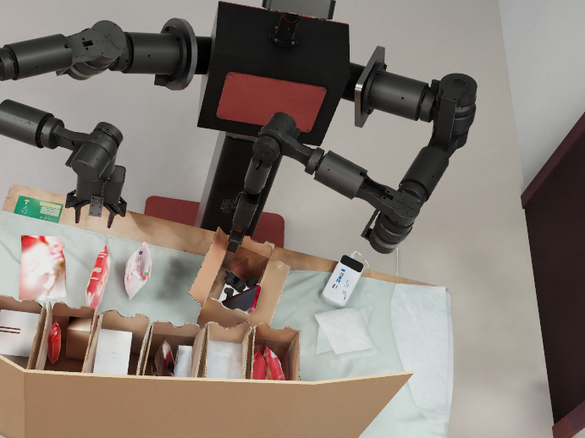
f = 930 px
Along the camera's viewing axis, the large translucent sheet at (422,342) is 2.41 m out.
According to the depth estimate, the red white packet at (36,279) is 2.25 m from the camera.
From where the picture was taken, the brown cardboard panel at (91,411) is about 1.86 m away.
